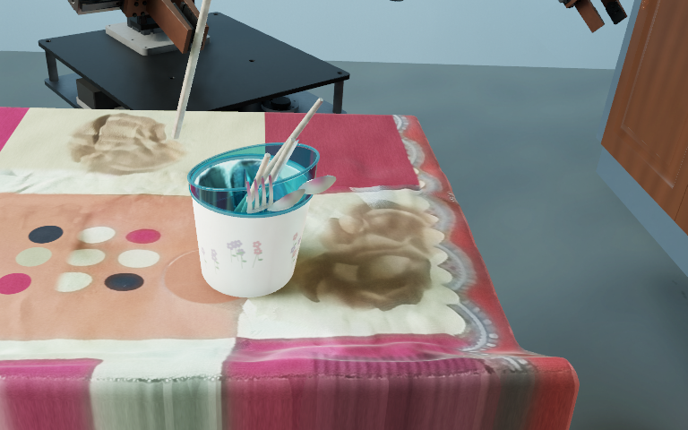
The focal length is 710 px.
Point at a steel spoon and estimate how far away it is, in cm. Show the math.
Location: (281, 203)
Endpoints: (270, 210), (304, 192)
Apparent size = √((304 − 270)² + (210 − 192)²) = 38 px
Actual size ≈ 3.5 cm
Distance = focal length × actual size / apparent size = 710 × 3.5 / 38 = 65.4 cm
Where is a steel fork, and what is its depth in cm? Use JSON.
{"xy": [262, 207], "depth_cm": 63.5}
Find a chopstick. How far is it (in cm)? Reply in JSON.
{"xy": [174, 135], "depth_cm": 70.7}
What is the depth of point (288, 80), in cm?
146.6
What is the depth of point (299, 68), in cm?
152.8
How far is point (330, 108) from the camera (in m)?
1.582
